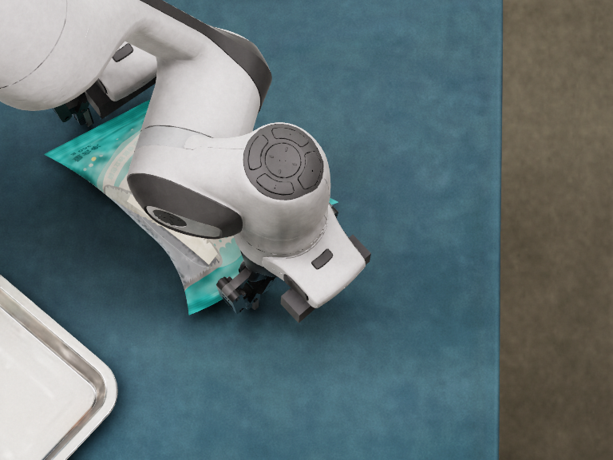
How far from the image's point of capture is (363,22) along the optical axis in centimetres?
257.6

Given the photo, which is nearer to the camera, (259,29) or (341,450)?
(341,450)

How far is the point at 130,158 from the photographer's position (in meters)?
2.476

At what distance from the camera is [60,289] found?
2479 millimetres

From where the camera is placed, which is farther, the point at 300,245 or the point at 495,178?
the point at 495,178

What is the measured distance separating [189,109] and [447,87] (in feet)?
1.423

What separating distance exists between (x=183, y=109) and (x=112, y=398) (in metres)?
0.357

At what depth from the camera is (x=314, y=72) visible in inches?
100.68

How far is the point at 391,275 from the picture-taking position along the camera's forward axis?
8.132 ft

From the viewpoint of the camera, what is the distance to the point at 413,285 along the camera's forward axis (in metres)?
2.475

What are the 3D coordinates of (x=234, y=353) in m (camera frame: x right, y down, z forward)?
(-0.071, 0.121, 2.453)

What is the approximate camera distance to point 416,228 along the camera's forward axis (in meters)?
2.496

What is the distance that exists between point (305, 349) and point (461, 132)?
0.916 ft

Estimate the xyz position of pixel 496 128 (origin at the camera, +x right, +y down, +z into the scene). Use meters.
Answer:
(0.193, -0.103, 2.533)

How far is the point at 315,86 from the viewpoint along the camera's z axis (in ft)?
8.372

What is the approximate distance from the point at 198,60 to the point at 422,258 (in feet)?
1.298

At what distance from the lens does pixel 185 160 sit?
85.66 inches

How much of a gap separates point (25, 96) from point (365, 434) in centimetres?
58.0

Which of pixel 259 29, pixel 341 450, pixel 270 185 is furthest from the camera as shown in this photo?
pixel 259 29

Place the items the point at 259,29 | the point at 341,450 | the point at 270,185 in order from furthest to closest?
the point at 259,29, the point at 341,450, the point at 270,185

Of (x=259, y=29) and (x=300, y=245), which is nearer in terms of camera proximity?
(x=300, y=245)

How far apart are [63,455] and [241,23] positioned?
0.495 meters

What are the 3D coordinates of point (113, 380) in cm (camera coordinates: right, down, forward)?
(-18.7, 14.6, 242.4)
